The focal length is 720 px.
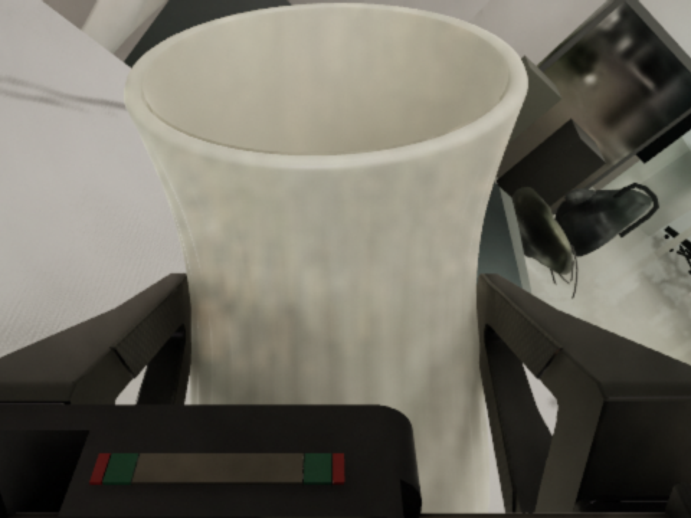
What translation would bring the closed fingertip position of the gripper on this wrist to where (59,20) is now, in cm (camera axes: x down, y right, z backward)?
(-19.1, -21.5, -36.0)

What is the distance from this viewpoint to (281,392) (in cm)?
15.2

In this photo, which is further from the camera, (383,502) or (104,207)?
(104,207)

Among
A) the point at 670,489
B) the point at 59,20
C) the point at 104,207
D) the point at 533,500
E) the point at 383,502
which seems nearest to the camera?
the point at 383,502

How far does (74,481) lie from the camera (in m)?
0.094

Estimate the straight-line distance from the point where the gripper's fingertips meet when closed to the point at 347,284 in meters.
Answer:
0.054

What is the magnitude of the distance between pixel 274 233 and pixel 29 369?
0.045 m

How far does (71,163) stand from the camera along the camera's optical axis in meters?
0.462

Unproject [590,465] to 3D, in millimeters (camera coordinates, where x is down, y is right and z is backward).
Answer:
(33, 39, -116)

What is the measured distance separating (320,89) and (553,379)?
0.300 ft

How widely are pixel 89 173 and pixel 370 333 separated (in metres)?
0.375

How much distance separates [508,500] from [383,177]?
8.3 cm

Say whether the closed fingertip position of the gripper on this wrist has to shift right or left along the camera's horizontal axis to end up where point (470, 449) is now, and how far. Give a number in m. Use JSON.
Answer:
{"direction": "right", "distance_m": 0.034}

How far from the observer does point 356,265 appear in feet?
0.428

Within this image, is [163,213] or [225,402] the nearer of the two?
[225,402]

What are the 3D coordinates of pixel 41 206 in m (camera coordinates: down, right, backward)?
(-0.031, -0.179, -0.422)

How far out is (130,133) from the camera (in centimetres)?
52.3

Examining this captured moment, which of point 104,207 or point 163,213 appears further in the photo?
point 163,213

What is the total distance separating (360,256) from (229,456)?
46 millimetres

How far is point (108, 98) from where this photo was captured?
53.0 centimetres

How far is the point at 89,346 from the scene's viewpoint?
0.125 meters

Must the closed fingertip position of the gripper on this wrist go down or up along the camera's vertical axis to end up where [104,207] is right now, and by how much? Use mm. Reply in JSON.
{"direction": "up", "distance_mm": 42}

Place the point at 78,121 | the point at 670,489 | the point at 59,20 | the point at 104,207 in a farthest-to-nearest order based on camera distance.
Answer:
the point at 59,20 → the point at 78,121 → the point at 104,207 → the point at 670,489

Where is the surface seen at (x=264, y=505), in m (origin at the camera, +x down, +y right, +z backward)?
(0.031, -0.010, -0.091)

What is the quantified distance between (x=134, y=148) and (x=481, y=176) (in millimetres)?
426

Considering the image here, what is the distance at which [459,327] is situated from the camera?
6.27 inches

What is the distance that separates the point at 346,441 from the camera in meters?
0.100
